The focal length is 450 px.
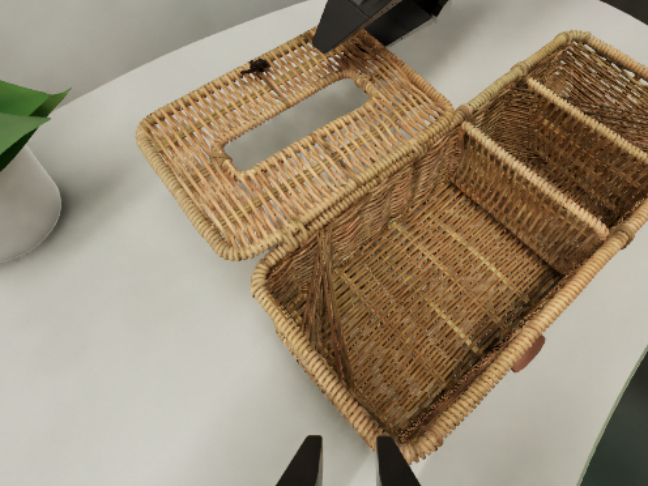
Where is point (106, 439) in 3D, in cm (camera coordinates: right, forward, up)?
(-13.9, 31.8, -12.4)

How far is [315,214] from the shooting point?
10.35 inches

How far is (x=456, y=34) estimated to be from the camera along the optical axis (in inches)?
17.82

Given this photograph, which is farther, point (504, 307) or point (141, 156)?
point (141, 156)

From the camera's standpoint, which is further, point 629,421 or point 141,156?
point 629,421

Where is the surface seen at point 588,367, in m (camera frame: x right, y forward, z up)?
(0.183, 0.311, -0.085)

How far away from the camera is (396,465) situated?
11.1 cm

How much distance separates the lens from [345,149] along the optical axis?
0.927 ft

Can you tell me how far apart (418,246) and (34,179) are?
0.290 meters

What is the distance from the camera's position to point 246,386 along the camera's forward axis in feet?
1.064

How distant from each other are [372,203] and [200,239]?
153 mm

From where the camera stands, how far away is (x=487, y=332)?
0.326 metres

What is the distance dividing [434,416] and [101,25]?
0.459 m

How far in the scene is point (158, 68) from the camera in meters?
0.456

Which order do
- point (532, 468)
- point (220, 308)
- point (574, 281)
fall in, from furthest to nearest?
point (220, 308), point (532, 468), point (574, 281)

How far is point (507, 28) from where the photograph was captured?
17.81 inches

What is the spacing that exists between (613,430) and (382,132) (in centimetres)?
100.1

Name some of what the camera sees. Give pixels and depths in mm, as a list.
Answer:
- tan wicker box (512,98): 320 mm
